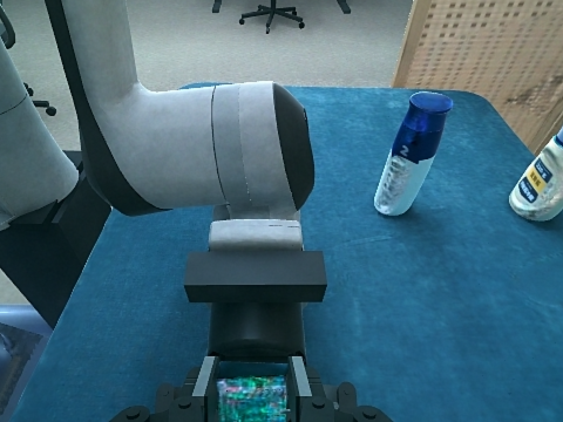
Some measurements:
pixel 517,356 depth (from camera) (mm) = 381
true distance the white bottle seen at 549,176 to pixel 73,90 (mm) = 551
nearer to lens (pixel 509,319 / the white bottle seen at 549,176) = pixel 509,319
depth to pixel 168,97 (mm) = 258
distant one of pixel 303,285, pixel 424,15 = pixel 424,15
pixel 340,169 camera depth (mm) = 594
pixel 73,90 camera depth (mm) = 228
